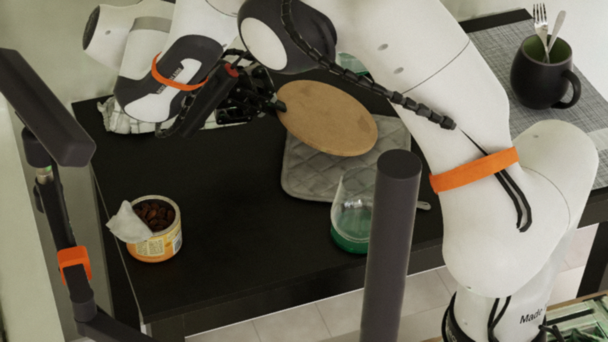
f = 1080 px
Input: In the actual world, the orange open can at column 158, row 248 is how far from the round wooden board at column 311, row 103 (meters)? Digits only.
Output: 0.38
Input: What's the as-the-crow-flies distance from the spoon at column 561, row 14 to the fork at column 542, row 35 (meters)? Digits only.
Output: 0.05
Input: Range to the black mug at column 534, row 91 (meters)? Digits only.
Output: 1.86
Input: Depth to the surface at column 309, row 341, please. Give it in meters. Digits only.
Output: 2.45
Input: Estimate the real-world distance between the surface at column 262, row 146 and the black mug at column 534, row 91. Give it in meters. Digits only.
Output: 0.48
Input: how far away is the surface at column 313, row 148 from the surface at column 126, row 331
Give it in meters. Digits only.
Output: 0.84
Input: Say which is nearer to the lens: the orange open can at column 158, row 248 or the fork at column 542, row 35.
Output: orange open can
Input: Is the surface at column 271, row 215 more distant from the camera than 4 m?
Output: No.
